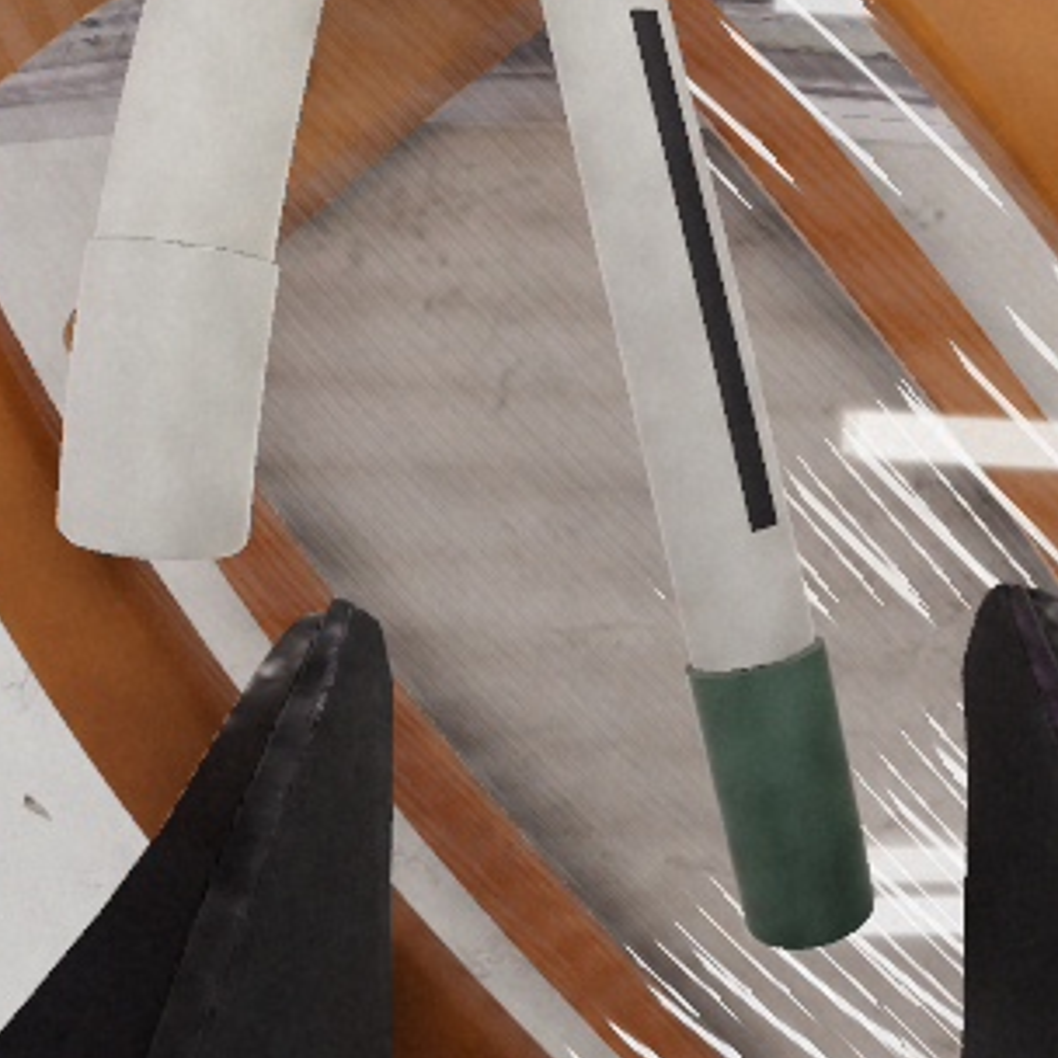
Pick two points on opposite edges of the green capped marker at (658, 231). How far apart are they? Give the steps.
True size: about 1.2 cm
Edge pixels: (595, 246), (720, 218)
Size in the image = sqrt((720 - 595)^2 + (246 - 218)^2) = 128 px
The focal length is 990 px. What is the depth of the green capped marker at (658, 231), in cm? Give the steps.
Distance = focal length * true size / size in the image = 990 * 1.2 / 128 = 9.3 cm
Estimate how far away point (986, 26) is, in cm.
9.4
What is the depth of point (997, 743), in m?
0.077
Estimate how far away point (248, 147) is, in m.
0.087
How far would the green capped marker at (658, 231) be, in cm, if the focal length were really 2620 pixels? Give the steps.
Distance = focal length * true size / size in the image = 2620 * 1.2 / 128 = 24.6 cm
